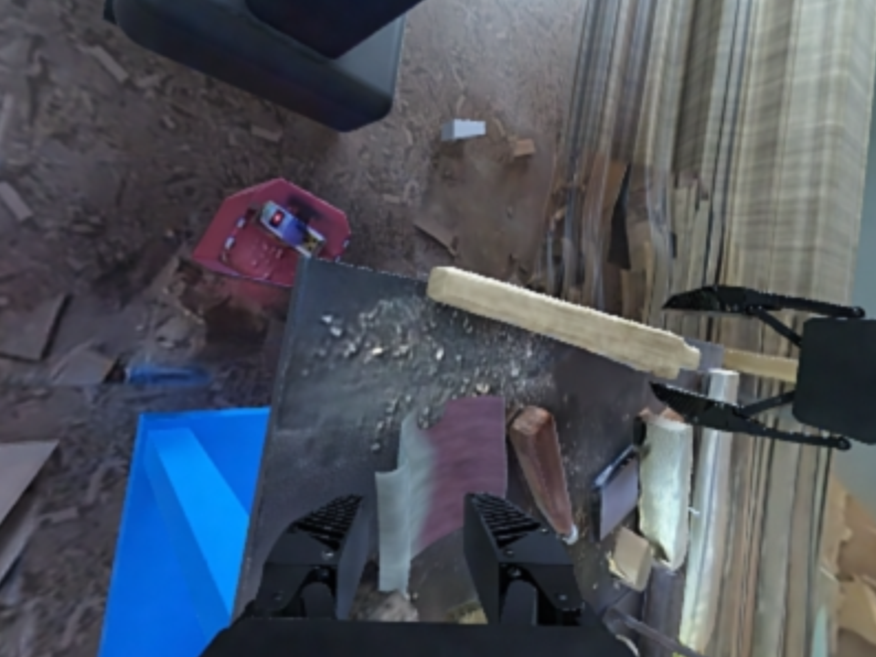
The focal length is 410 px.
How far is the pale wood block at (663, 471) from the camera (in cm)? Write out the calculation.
True size ~ 17.4 cm
Opposite edges: (663, 416), (663, 566)
Size in pixels = 566 - 416 = 150 px
Distance from the camera = focal length * true size / size in pixels = 410 * 17.4 / 150 = 47.6 cm
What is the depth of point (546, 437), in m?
0.31
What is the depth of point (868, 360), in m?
0.27
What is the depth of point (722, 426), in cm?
32.6
